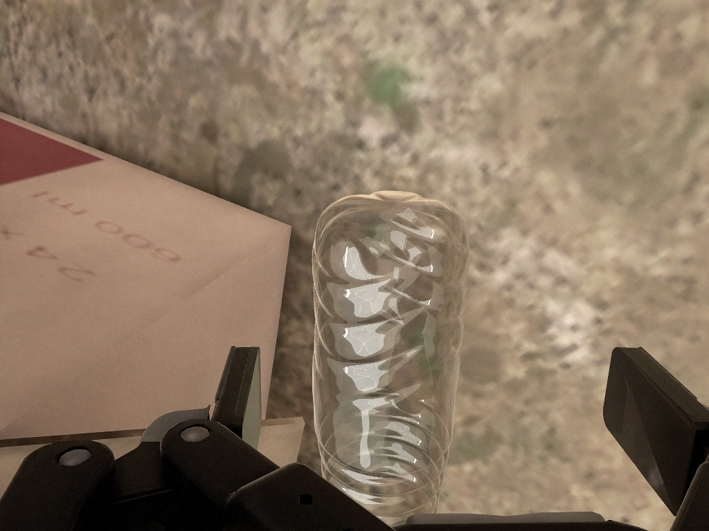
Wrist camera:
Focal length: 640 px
Input: whether the clear plastic bottle @ [410, 267] is farther from the viewer than the spot at [556, 449]
1) Yes 2) No
Output: 2
Input: whether the spot at [87, 368] is farther from the viewer than the spot at [95, 236]
1) Yes 2) No
Output: 2
Input: whether the spot at [292, 343] is farther from the viewer than the spot at [107, 382]
1) No 2) Yes
Output: 2
Input: whether the spot at [284, 104] is farther from the viewer than the spot at [584, 211]
1) No 2) Yes
Output: 2
Input: Using depth, how far is the spot at [284, 104] from the spot at [556, 449]?
1) 0.130 metres 2) 0.324 metres 3) 0.205 metres
Output: 3
